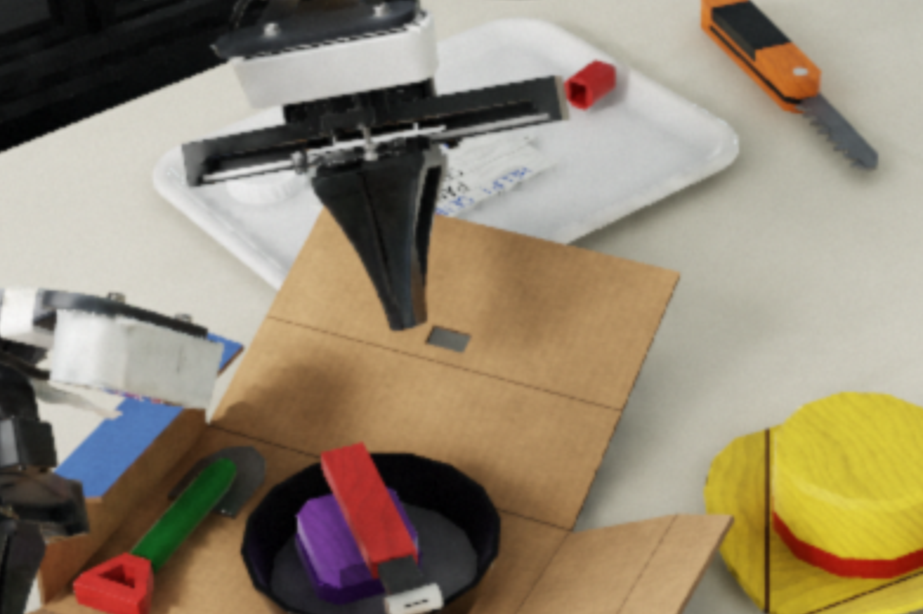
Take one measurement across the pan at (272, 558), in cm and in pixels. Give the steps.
Actual size ≈ 10.3 cm
Edge pixels: (245, 524), (488, 579)
Size in pixels = √((488 − 245)² + (579 − 524)²) = 249 px
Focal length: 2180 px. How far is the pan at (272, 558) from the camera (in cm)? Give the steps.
Depth = focal length × actual size / size in pixels = 2180 × 10.3 / 249 = 90.2 cm
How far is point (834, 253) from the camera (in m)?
1.065
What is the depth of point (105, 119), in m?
1.185
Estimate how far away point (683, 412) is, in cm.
96.5
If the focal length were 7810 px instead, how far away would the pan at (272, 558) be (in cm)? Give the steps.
Depth = focal length × actual size / size in pixels = 7810 × 10.3 / 249 = 323.1 cm
